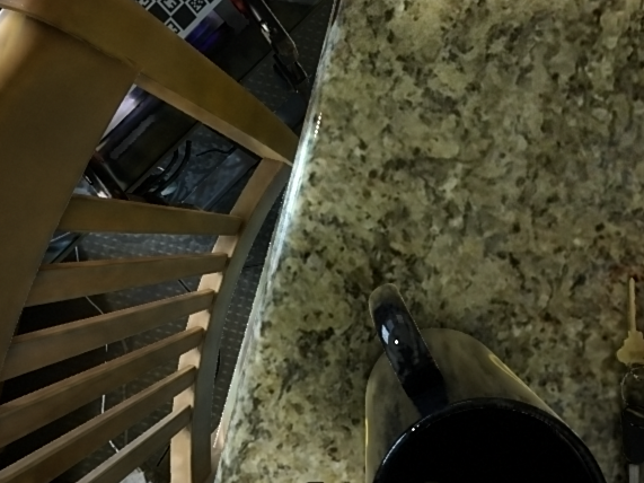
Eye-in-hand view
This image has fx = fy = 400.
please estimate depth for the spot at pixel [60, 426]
roughly 1313 mm
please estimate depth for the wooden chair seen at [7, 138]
roughly 195 mm
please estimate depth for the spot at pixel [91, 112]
roughly 218 mm
